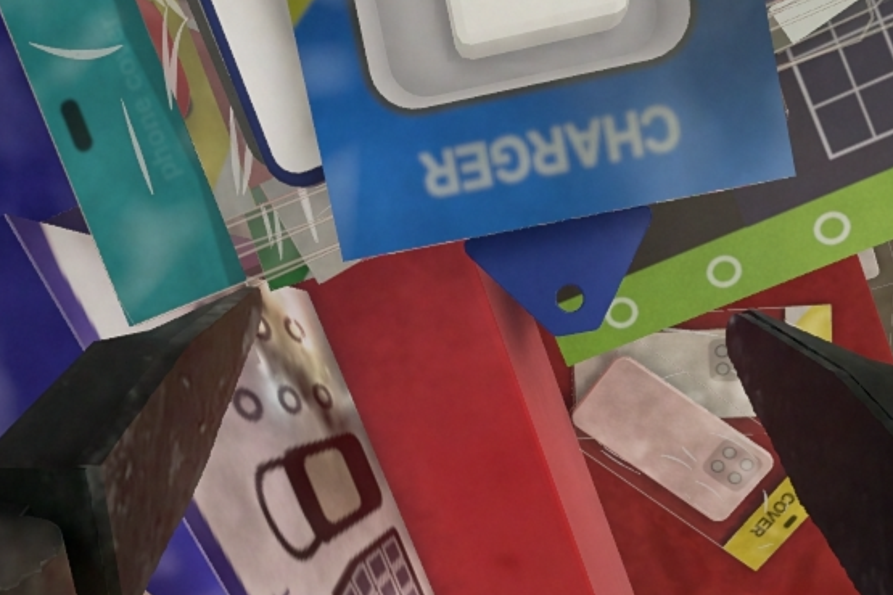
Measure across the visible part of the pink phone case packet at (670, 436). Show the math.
Real span ≈ 21.5 cm
Opposite edges: (592, 382), (798, 525)
Span in pixels = √((798 - 592)² + (525 - 382)²) = 251 px
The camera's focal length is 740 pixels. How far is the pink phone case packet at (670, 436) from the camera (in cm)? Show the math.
Distance from the camera = focal length · real span / span in pixels = 740 · 21.5 / 251 = 63.4 cm
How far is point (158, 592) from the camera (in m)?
0.236
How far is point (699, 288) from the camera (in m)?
0.394
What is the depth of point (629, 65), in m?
0.145
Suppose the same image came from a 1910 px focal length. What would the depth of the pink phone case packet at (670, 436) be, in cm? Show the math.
Distance from the camera = focal length · real span / span in pixels = 1910 · 21.5 / 251 = 163.6 cm
